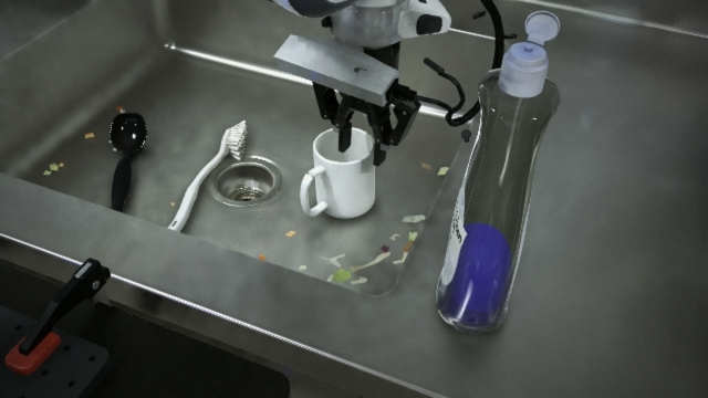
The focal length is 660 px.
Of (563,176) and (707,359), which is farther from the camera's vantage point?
(563,176)

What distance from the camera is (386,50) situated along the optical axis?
0.73 m

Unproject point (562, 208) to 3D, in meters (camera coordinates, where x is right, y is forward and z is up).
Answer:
(0.226, 0.717, -0.010)

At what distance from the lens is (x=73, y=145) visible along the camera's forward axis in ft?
3.39

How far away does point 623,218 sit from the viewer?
2.321ft

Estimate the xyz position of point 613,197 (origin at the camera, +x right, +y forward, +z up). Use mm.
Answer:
(286, 732, 2)

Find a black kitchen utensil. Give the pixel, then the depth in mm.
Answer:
(135, 134), 1042 mm

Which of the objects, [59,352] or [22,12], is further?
[22,12]

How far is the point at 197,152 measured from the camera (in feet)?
3.42

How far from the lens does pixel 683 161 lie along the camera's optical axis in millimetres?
780

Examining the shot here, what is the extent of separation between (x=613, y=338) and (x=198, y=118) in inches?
29.67

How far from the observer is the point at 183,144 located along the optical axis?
1.05 metres

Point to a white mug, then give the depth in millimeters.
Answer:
[333, 186], 894 millimeters

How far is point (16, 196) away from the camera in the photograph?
71.0 centimetres

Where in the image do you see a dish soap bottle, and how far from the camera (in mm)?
[497, 186], 470 mm

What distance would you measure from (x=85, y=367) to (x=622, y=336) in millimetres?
461

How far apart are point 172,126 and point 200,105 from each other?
0.232 feet

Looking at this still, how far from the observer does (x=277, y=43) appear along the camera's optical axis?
115.3 centimetres

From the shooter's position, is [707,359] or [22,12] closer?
[707,359]

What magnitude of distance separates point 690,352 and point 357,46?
438 mm

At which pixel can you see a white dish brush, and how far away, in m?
(235, 146), 1.038 m
